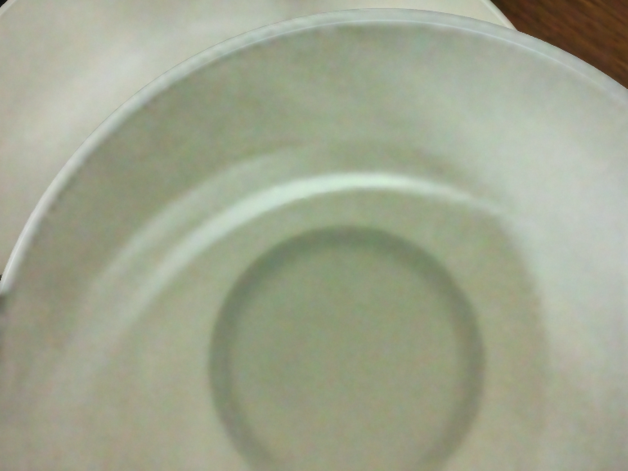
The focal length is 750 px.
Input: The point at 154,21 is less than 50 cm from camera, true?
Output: Yes
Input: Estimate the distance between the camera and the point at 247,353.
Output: 15.0 cm
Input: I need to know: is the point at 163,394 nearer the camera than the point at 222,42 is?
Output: No
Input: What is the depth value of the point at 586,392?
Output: 10.6 cm
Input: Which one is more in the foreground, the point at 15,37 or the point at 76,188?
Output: The point at 76,188
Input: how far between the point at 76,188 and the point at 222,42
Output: 2.0 cm
